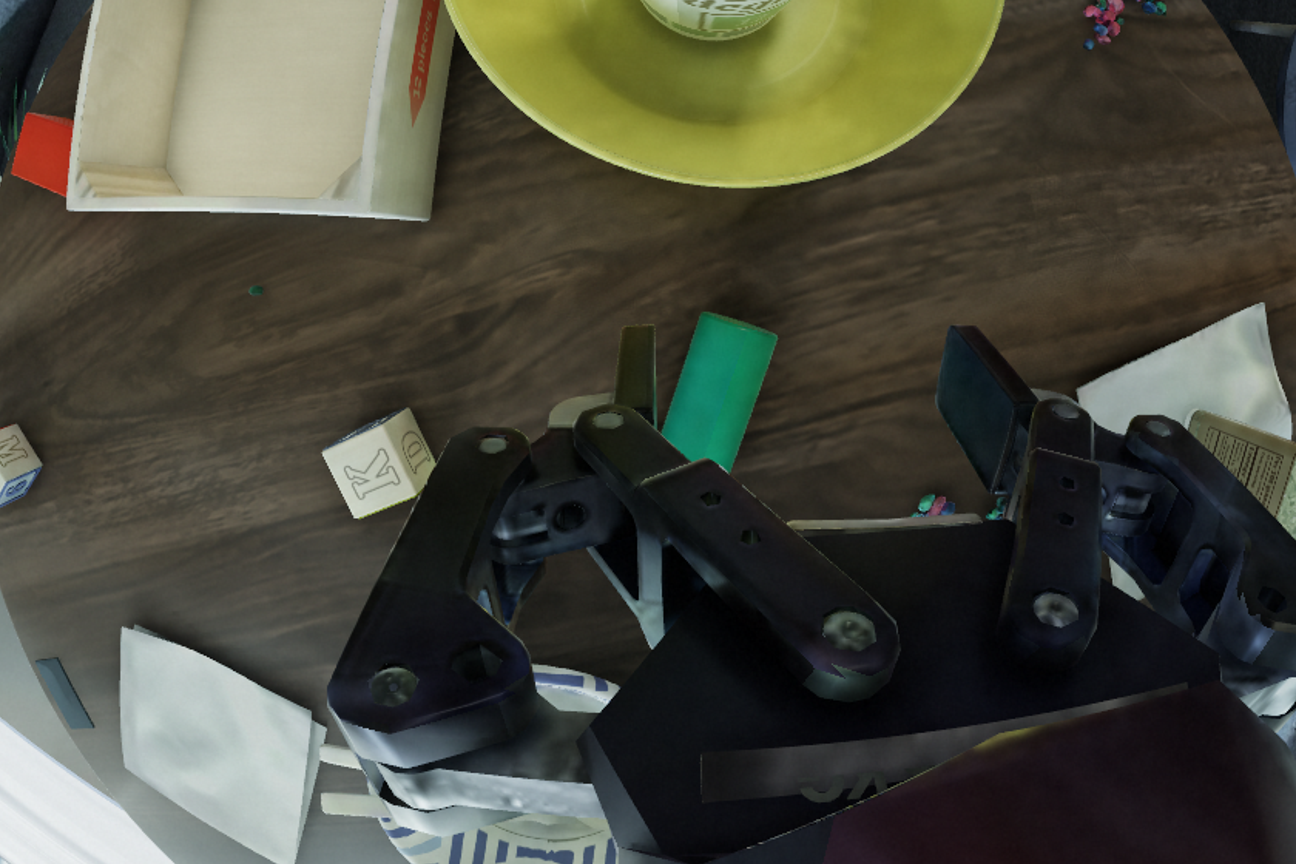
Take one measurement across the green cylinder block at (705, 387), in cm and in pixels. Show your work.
Actual size: about 2.8 cm
Edges: (678, 378), (754, 403)
Apparent size = sqrt((754 - 678)^2 + (403 - 378)^2) = 80 px
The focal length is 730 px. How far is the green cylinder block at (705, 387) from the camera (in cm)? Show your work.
Distance from the camera = focal length * actual size / apparent size = 730 * 2.8 / 80 = 25.5 cm
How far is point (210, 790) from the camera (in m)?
0.32
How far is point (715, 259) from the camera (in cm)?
26.4
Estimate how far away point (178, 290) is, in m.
0.27
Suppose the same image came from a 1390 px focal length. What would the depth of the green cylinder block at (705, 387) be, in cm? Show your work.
Distance from the camera = focal length * actual size / apparent size = 1390 * 2.8 / 80 = 48.6 cm
